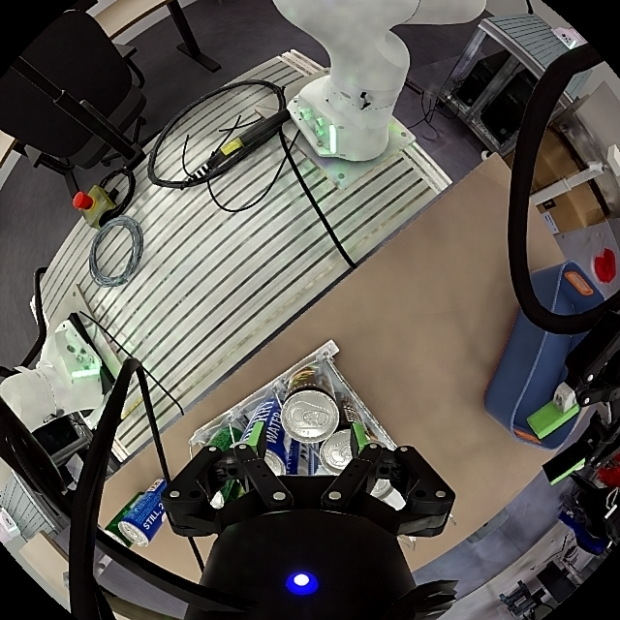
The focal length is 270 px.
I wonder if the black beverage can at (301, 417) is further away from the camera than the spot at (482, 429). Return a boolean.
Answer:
false
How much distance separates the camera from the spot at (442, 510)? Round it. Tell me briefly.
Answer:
Around 3 inches.
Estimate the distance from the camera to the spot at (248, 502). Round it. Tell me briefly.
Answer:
Around 4 inches.
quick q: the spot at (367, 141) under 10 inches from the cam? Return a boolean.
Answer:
false
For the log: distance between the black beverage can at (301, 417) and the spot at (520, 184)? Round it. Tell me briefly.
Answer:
Estimated: 11 inches.
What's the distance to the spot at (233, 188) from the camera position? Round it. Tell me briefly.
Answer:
Roughly 19 inches.
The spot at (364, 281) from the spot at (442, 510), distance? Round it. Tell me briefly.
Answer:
Estimated: 11 inches.
